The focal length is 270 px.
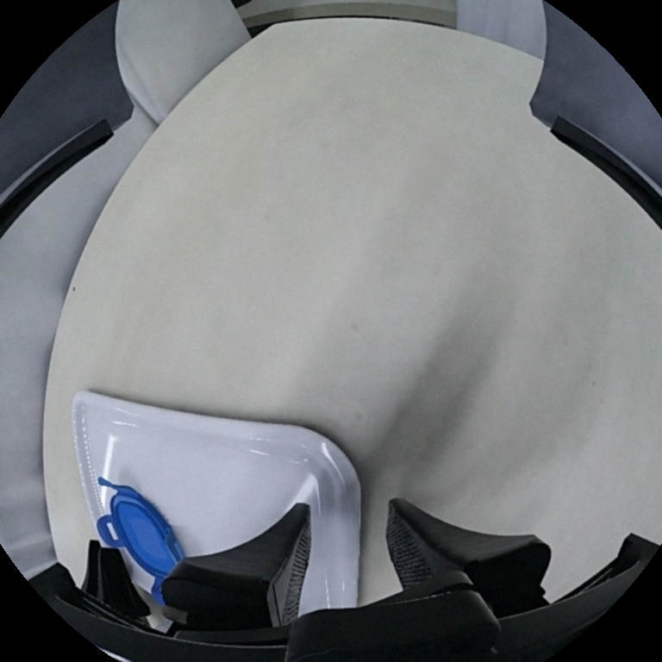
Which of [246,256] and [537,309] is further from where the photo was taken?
[246,256]

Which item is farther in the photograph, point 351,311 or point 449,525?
point 351,311

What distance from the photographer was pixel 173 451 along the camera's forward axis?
136 mm

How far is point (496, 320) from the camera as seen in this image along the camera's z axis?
4.24 inches

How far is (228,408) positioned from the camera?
5.21 inches

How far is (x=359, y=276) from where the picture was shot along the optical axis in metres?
0.125

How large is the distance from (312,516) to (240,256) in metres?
0.143

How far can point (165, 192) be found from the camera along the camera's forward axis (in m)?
0.170

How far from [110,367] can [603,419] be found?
0.325 meters

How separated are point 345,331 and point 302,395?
36mm

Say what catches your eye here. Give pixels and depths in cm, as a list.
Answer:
- blue lid (132, 533): 13.5 cm

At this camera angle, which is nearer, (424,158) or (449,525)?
(449,525)

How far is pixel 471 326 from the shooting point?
110 mm

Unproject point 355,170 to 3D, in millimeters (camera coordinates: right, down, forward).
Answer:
(14, -90, 133)

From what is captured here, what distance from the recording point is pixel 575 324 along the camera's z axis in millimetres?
96

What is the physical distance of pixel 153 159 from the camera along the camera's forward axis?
0.186 metres

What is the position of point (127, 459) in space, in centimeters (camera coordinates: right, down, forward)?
(-15.2, 9.6, 14.6)

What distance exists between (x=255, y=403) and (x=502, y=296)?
13.0 cm
